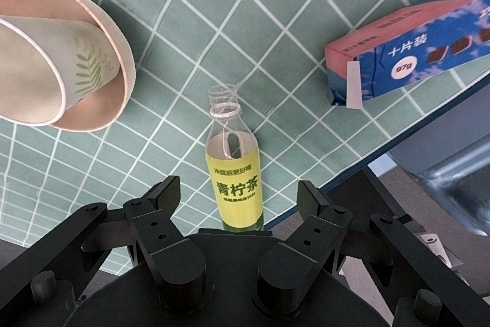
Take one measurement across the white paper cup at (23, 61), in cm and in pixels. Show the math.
True span ≈ 7.1 cm
Edge pixels: (16, 122), (29, 17)
Span in the image = sqrt((29 - 16)^2 + (122 - 17)^2) = 106 px
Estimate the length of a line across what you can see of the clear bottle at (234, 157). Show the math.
True span ≈ 5.6 cm
Edge pixels: (206, 160), (258, 156)
Span in the image = sqrt((258 - 206)^2 + (160 - 156)^2) = 52 px
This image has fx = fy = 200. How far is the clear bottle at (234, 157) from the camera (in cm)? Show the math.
Depth = focal length * true span / span in the image = 200 * 5.6 / 52 = 21.5 cm
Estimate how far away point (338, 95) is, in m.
0.180
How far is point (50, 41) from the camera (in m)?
0.124
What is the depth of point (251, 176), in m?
0.211
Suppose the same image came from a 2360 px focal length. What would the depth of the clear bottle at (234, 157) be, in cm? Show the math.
Depth = focal length * true span / span in the image = 2360 * 5.6 / 52 = 254.2 cm
